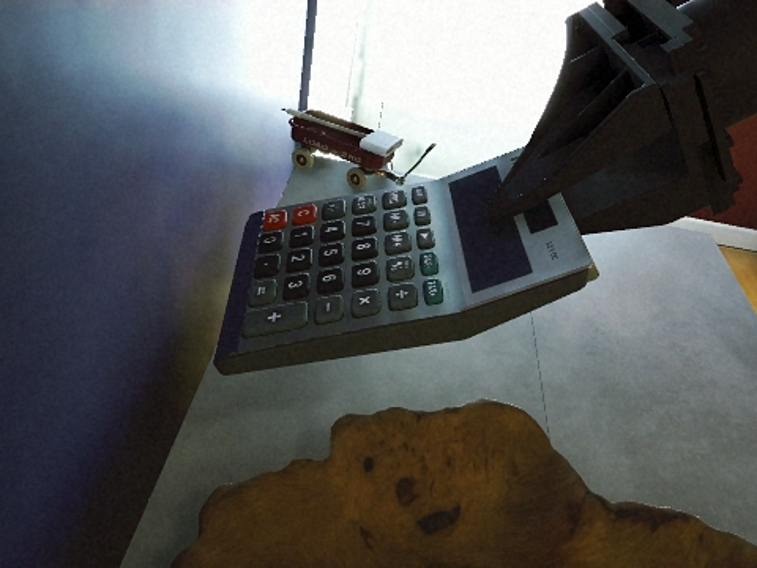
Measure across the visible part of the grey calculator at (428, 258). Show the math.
True size ~ 14.0 cm
Endpoints: (225, 309), (575, 223)
Size in pixels = sqrt((575 - 225)**2 + (309 - 223)**2) = 360 px
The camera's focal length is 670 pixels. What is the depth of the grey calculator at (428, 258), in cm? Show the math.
Depth = focal length * true size / size in pixels = 670 * 14.0 / 360 = 26.1 cm
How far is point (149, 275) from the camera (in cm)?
39.2
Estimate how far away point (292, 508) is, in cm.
31.1
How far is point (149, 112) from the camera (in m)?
0.347
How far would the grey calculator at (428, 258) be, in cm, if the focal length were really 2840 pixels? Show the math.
Depth = focal length * true size / size in pixels = 2840 * 14.0 / 360 = 110.4 cm
